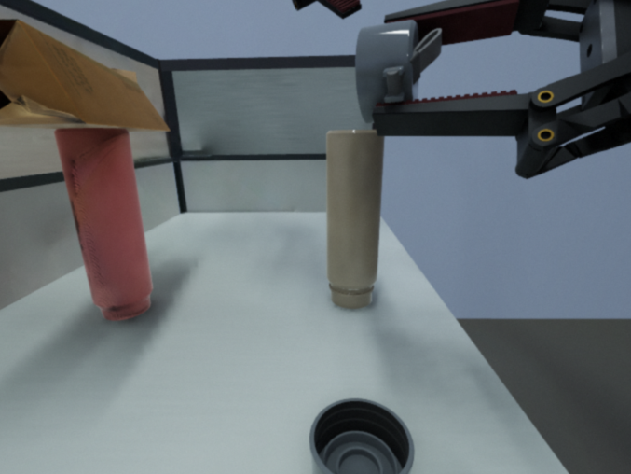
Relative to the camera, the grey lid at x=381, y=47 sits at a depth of 17.3 centimetres.
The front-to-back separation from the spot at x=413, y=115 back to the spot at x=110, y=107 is 9.4 centimetres.
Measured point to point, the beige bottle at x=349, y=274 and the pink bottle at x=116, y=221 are 23.2 centimetres apart.
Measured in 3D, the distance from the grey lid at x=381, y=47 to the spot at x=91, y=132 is 24.9 centimetres.
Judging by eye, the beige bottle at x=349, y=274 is 33.4 centimetres from the camera.
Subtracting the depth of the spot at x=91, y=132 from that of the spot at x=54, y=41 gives -4.9 centimetres.
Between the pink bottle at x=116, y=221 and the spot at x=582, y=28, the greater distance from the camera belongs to the pink bottle at x=116, y=221.
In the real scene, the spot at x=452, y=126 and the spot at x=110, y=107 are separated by 26.7 centimetres, point to point.
